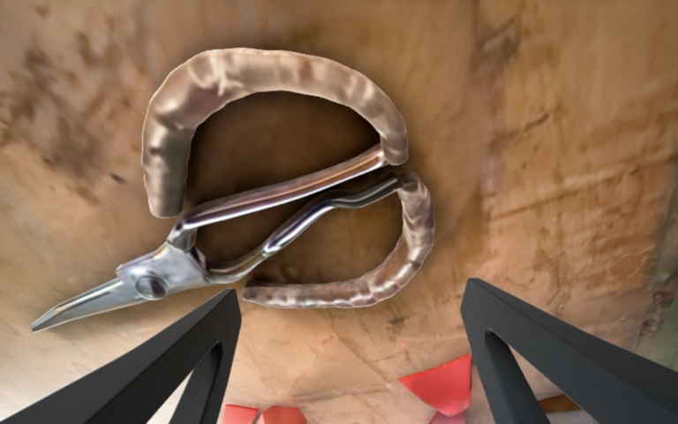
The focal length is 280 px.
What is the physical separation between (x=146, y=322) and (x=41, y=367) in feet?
0.32

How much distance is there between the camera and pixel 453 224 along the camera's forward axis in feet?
0.45

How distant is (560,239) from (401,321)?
3.80 inches

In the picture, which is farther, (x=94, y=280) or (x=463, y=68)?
(x=94, y=280)

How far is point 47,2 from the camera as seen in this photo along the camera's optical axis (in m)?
0.09

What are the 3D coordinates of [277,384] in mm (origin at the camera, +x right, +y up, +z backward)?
(-46, -128, -210)

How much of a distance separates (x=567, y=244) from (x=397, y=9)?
0.14m

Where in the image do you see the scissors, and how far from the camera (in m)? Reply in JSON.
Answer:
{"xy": [167, 152], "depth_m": 0.099}

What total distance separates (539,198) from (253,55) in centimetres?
13.3

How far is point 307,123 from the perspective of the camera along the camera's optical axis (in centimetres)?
11.0

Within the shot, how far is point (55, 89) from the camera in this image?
0.10 metres

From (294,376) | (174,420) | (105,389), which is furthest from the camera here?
(294,376)

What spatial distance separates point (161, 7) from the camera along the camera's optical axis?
0.294 ft

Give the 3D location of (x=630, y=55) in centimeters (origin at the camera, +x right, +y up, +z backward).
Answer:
(10.3, 5.5, -10.0)

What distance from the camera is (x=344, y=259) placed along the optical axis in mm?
147

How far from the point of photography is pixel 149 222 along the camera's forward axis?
132mm

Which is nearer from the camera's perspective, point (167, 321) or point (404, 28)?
point (404, 28)

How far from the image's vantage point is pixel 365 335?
0.18 meters
